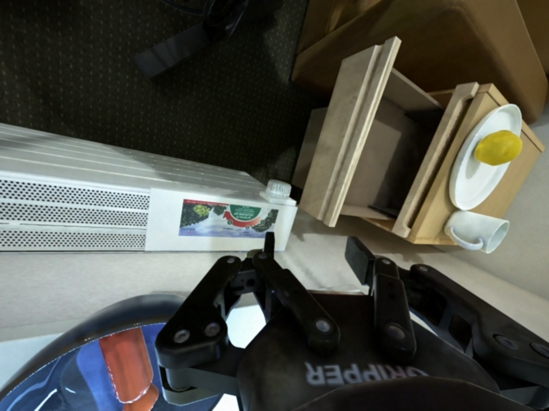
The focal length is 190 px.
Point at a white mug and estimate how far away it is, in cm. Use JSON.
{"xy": [462, 233], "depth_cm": 50.1}
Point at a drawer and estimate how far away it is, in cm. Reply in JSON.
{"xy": [408, 214], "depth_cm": 51.4}
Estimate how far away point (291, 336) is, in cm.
6.9
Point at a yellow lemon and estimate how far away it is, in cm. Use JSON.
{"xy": [487, 149], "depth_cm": 42.8}
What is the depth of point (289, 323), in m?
0.074
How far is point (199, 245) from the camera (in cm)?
38.9
